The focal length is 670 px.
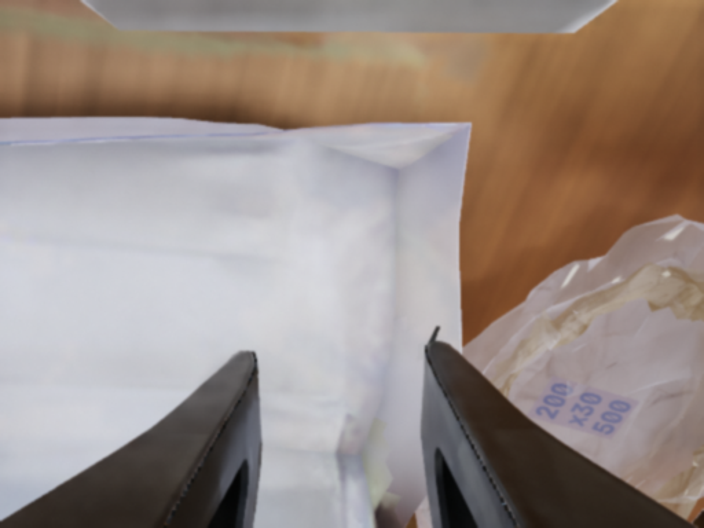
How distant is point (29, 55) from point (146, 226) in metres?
0.055

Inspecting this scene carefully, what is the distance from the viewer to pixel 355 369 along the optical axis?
22.8 cm

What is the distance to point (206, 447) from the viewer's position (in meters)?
0.075

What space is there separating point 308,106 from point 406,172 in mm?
33

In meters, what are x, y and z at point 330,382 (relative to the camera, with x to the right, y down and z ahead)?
(-0.007, 0.040, 0.229)

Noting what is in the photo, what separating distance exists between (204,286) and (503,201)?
9.6cm

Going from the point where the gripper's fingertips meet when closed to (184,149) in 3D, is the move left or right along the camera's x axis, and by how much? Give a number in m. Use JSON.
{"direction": "left", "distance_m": 0.044}

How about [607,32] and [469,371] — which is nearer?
[469,371]

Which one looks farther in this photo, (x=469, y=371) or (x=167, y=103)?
(x=167, y=103)

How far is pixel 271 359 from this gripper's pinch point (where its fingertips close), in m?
0.110

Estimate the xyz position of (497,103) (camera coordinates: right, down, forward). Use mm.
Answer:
(41, -45, 191)

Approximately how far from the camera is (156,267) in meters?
0.203

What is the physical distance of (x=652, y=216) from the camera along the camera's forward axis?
0.690 feet

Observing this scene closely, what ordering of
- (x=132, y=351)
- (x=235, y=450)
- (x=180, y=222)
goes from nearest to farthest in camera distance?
(x=235, y=450), (x=180, y=222), (x=132, y=351)

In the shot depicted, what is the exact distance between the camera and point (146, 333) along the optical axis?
21.4 cm

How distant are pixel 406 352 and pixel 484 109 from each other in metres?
0.080

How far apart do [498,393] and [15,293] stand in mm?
170

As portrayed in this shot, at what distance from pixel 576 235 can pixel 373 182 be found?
0.227ft

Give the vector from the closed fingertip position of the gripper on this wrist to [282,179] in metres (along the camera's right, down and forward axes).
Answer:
(-0.018, -0.043, 0.074)

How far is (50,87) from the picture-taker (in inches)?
7.30

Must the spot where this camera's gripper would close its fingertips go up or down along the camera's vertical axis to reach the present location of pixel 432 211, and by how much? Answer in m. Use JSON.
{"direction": "up", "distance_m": 0.033}

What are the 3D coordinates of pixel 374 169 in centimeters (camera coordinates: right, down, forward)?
(0.6, -2.7, 19.2)

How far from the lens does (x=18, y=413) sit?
8.83 inches

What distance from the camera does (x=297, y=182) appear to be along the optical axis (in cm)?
19.1

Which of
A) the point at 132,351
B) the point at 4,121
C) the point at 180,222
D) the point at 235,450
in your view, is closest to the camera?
the point at 235,450

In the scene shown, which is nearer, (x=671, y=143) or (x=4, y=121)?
(x=4, y=121)

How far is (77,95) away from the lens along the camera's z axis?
187mm
